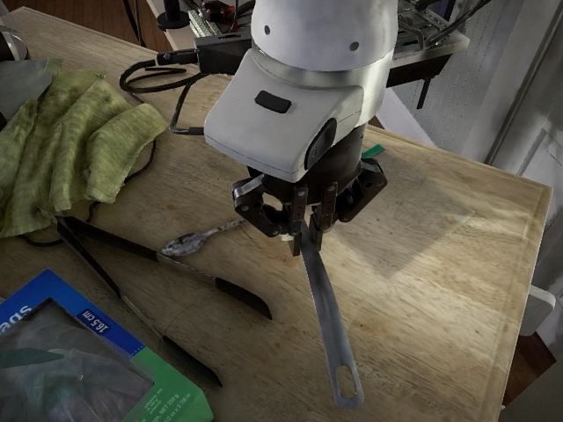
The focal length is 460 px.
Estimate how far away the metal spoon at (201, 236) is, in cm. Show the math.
Real size ≈ 8.8 cm
Edges: (166, 254), (233, 221)
Size in pixels = √((233 − 166)² + (254 − 221)²) = 75 px
Depth = focal length × real size ÷ size in pixels = 460 × 8.8 ÷ 75 = 54.0 cm
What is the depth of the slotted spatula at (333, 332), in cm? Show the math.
Real size ≈ 15.8 cm
Edges: (311, 232), (351, 408)
Size in pixels = √((351 − 311)² + (408 − 232)²) = 180 px
Depth = focal length × real size ÷ size in pixels = 460 × 15.8 ÷ 180 = 40.4 cm
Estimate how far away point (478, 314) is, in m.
0.492
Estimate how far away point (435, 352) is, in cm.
46.4
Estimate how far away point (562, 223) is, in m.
1.295
